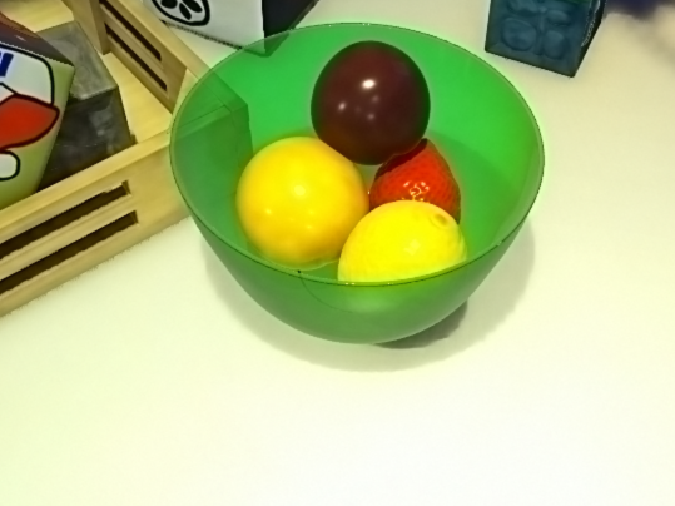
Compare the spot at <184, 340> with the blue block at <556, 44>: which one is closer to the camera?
The spot at <184, 340> is in front.

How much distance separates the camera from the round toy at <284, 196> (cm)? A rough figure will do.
I'd say 44 centimeters.

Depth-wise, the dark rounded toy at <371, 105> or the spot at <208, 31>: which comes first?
The dark rounded toy at <371, 105>, it seems.

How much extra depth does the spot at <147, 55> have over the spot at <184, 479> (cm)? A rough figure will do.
By about 12 centimeters.

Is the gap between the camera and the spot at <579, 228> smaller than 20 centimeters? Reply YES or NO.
NO

